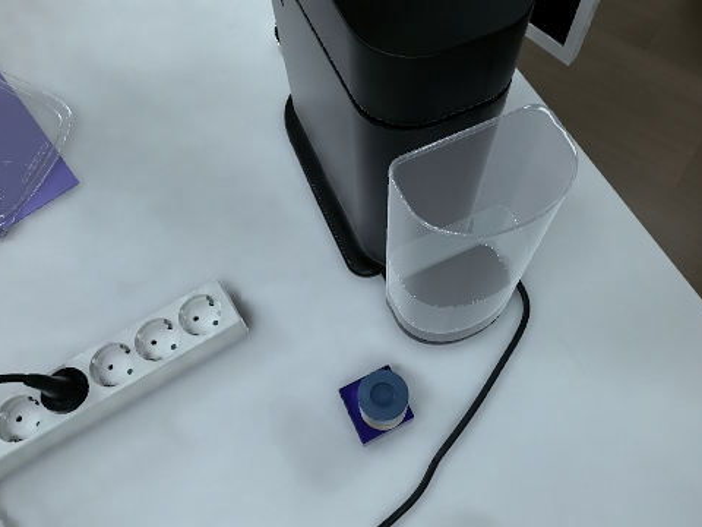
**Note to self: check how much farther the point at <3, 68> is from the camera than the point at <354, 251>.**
Approximately 126 mm.

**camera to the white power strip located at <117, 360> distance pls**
Approximately 533 mm.

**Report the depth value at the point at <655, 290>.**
Approximately 559 mm.

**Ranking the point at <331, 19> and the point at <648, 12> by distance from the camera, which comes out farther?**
The point at <648, 12>.

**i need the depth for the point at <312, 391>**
Approximately 537 mm.

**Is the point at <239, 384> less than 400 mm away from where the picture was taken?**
No.

